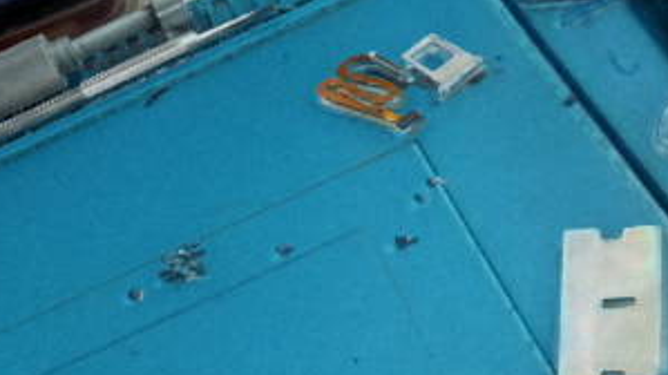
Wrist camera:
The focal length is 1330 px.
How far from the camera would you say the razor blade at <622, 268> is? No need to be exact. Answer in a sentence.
I'd say 10 in.
